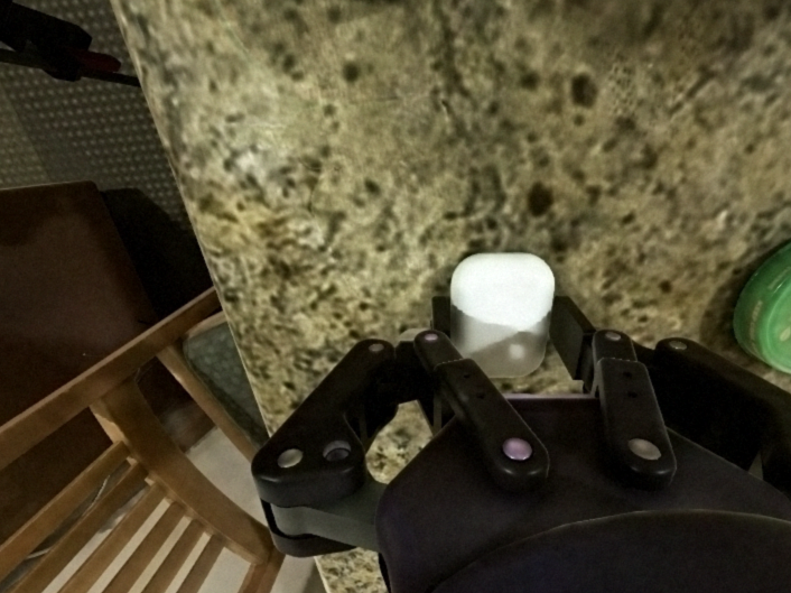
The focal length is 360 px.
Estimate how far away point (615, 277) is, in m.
0.170
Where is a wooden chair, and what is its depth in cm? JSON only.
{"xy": [184, 342], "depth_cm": 63.4}
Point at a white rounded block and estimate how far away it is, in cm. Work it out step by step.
Location: (496, 315)
Edges: (502, 253), (502, 377)
Size in the image = 377 - 253 = 124 px
Real size ≈ 5.7 cm
Depth = focal length × real size / size in the image = 360 × 5.7 / 124 = 16.5 cm
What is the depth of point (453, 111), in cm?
14.1
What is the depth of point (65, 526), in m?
0.840
